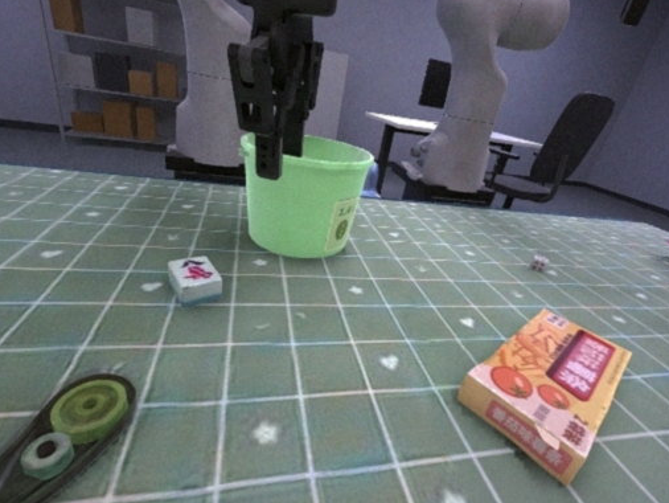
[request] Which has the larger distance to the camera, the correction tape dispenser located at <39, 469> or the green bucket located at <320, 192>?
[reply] the green bucket
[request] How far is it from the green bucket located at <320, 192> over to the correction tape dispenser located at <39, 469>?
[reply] approx. 271 millimetres
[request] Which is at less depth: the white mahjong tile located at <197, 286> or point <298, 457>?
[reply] point <298, 457>
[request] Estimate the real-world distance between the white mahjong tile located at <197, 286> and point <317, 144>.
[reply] approx. 259 millimetres
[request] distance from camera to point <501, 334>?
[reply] approx. 314 millimetres
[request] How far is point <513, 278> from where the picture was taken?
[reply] approx. 423 millimetres
